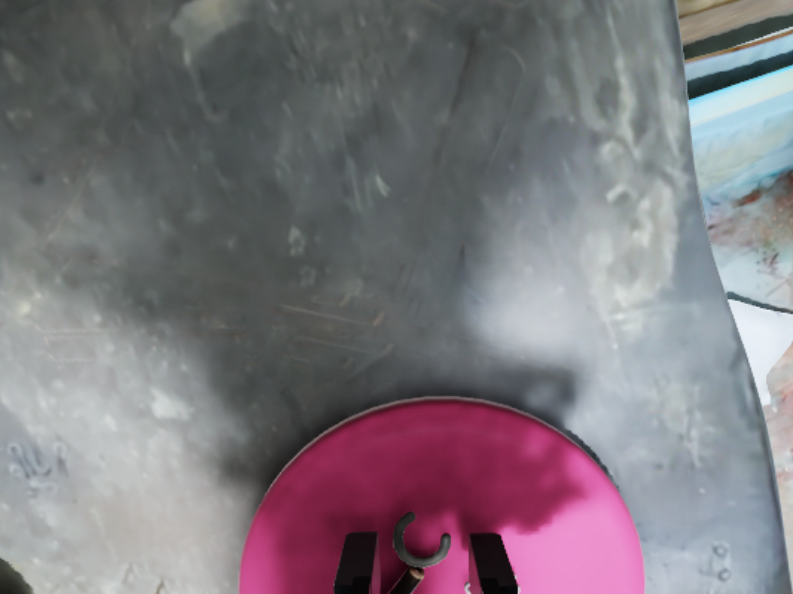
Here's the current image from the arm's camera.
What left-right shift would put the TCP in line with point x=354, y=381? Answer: Just about 0.8 inches left.
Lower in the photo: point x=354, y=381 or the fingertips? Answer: The fingertips are lower in the photo.
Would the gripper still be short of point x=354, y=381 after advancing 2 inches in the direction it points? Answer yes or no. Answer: no
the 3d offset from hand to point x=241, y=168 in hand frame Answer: Shift 2.0 inches left, 4.1 inches up and 0.7 inches forward.
